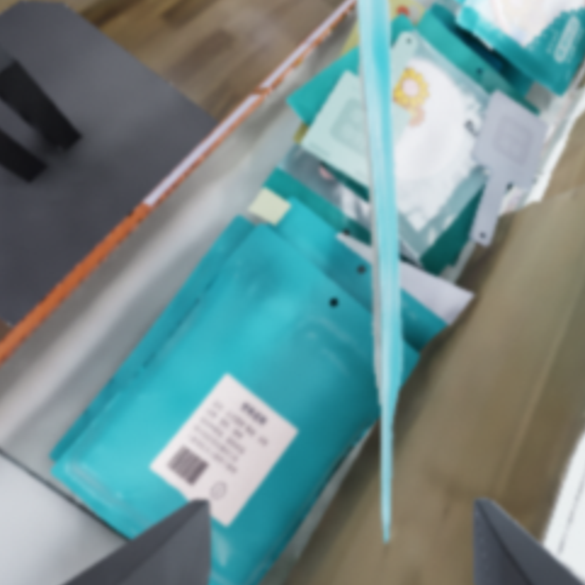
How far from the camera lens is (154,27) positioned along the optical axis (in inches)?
51.75

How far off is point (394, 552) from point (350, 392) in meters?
0.107

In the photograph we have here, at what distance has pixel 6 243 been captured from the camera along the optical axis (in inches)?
41.28

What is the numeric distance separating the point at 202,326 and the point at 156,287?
8.5 cm

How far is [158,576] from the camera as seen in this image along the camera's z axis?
0.075 metres

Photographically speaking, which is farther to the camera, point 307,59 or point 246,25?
point 246,25

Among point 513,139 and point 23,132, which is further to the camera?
point 23,132

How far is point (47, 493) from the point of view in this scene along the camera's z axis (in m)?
0.429

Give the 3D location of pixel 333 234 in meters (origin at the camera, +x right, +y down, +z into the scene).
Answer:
(0.040, -0.061, 0.403)

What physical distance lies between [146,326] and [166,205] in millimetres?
109

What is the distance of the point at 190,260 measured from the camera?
17.26 inches

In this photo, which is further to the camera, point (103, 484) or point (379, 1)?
point (103, 484)

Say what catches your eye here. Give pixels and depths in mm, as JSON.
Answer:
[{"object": "teal packet", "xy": [379, 226], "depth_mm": 92}]

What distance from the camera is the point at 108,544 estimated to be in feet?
1.428

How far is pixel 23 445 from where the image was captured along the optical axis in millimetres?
426

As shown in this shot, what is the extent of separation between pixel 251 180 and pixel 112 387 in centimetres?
20.8

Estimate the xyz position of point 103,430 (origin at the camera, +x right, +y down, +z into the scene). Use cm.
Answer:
(-12.8, 8.4, 38.7)

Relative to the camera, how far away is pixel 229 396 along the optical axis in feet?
1.240
